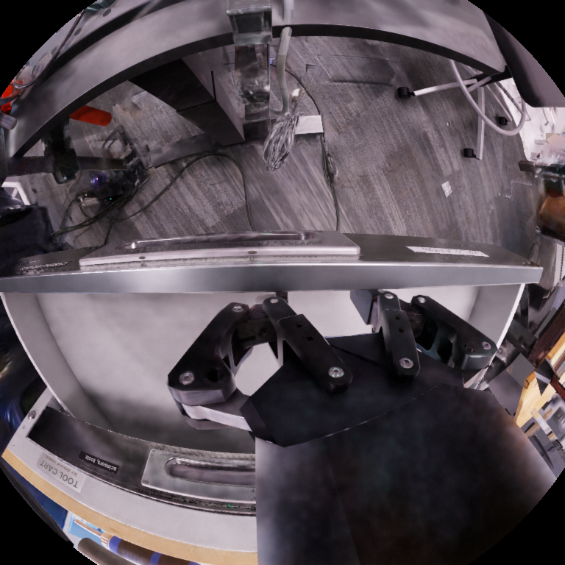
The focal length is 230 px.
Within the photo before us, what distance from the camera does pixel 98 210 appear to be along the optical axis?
76.9 centimetres

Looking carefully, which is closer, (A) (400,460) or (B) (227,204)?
(A) (400,460)

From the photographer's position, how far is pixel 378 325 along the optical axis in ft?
0.344

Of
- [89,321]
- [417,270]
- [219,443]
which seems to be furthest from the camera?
[219,443]

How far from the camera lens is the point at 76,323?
0.716ft

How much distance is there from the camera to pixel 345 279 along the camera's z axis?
0.127m

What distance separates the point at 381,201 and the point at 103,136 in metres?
1.199

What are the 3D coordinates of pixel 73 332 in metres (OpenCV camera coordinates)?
(-0.287, 0.068, 0.224)

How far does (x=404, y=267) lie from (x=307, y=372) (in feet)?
0.298

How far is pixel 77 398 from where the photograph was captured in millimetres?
253

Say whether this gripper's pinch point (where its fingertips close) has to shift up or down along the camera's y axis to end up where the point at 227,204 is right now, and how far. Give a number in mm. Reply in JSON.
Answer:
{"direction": "up", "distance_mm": 287}

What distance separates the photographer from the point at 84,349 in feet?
0.776

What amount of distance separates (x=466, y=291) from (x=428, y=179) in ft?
2.653

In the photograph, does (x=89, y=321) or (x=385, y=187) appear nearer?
(x=89, y=321)

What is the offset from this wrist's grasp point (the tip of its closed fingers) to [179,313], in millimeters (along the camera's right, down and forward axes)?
(-128, 30, 48)

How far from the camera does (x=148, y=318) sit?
21.6 centimetres

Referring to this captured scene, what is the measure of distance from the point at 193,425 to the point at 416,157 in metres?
1.041

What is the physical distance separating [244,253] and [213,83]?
37.6cm

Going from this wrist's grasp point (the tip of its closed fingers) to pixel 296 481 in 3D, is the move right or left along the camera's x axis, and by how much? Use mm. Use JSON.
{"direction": "left", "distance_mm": 23}

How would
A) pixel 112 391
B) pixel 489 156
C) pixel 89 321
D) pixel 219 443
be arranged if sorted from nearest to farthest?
pixel 89 321
pixel 112 391
pixel 219 443
pixel 489 156

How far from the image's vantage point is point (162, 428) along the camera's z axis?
309 millimetres

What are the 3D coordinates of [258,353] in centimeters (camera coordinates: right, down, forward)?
(-2.5, 7.5, 23.8)

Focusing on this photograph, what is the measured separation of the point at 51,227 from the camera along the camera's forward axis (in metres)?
0.768

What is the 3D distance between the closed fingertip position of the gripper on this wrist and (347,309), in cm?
6.9

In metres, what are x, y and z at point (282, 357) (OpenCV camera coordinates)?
(0.000, 0.033, 0.099)

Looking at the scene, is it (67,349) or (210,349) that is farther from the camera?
(67,349)

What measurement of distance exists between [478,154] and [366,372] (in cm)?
114.0
